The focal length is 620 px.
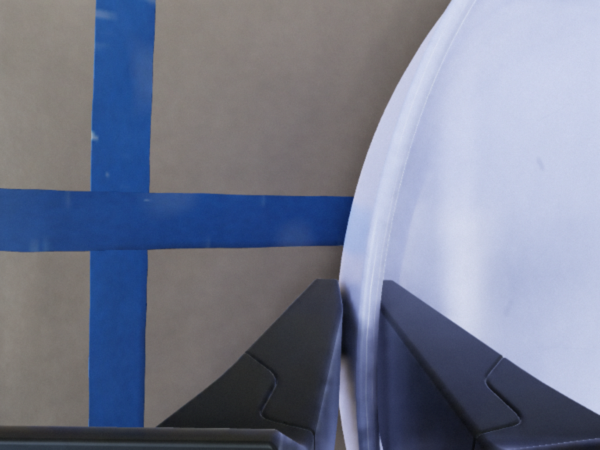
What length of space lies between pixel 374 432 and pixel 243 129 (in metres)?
0.07

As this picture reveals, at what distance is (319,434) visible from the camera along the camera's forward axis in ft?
0.21

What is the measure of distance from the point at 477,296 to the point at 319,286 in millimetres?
54

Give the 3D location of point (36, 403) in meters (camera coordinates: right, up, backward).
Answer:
(-0.047, -0.032, -0.110)

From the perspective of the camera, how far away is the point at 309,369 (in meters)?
0.07

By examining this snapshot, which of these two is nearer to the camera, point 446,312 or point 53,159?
point 53,159

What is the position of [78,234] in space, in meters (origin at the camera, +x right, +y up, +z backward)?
(-0.040, -0.002, -0.112)

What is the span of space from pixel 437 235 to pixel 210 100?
5.6cm

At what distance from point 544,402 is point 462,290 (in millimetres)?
76

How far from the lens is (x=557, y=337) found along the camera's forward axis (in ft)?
0.51

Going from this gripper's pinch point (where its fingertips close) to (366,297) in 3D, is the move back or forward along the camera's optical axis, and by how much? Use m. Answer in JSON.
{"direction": "back", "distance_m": 0.021}

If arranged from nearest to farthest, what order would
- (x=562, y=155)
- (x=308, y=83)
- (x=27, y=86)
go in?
(x=27, y=86) < (x=308, y=83) < (x=562, y=155)

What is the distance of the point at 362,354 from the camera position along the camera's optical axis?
9.0 cm

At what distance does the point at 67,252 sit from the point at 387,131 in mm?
60

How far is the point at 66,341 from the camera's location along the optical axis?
11.2cm

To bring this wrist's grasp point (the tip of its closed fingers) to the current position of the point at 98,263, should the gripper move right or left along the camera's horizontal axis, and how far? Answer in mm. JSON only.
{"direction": "left", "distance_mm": 45}

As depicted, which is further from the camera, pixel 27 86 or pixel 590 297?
pixel 590 297

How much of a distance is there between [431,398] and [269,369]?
0.73 inches

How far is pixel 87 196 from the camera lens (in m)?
0.11

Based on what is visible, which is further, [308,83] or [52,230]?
[308,83]

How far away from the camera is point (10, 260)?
10.7 centimetres

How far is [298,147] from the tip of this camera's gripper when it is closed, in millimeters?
39

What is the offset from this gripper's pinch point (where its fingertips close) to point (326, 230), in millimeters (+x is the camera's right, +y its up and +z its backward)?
(-3, 13, -25)

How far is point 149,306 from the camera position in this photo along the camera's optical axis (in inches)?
4.66

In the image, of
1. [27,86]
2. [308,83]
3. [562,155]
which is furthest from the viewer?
[562,155]

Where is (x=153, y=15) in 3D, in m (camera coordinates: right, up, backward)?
(-0.028, 0.039, -0.116)

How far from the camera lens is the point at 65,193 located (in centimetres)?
11.0
